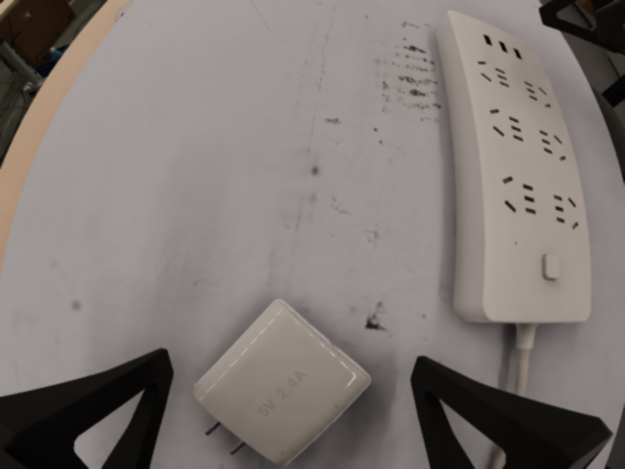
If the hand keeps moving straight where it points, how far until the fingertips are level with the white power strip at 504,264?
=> Approx. 1.1 centimeters.
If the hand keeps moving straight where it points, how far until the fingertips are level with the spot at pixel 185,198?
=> Approx. 5.2 centimeters.
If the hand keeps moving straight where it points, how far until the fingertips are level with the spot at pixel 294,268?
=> Approx. 3.5 centimeters.
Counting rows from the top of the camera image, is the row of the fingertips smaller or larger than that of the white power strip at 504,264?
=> Larger.
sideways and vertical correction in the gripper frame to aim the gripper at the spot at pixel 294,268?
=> Right: 0.1 centimeters / up: 2.9 centimeters.
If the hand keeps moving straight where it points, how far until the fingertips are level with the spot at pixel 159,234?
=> Approx. 4.3 centimeters.
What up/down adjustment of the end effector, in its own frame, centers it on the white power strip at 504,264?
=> Up: 3.7 centimeters.
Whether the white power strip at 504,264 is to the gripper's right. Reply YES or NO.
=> YES.
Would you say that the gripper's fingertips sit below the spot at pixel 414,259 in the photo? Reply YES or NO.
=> YES.
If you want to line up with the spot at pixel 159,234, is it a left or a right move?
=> Left.
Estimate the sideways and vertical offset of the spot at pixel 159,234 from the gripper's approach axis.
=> Left: 6.6 centimeters / up: 4.3 centimeters.
